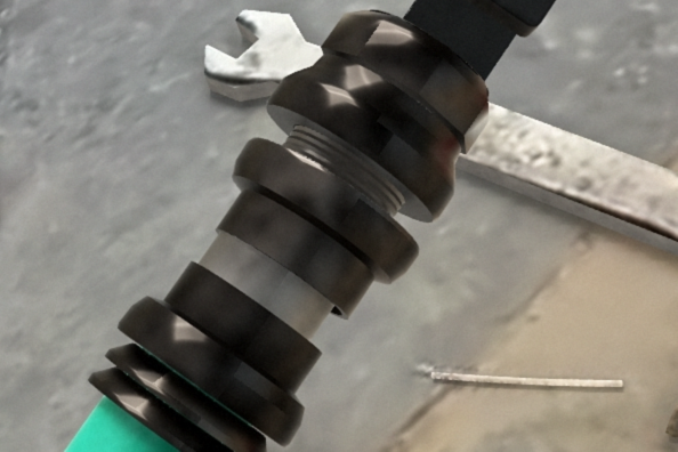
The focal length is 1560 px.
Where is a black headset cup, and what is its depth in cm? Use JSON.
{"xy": [206, 345], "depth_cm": 27.2}
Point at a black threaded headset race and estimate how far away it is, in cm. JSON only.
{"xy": [413, 136], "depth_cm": 27.8}
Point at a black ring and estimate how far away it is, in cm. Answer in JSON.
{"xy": [195, 409], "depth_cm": 27.1}
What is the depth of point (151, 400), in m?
0.273
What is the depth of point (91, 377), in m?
0.284
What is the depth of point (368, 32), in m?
0.286
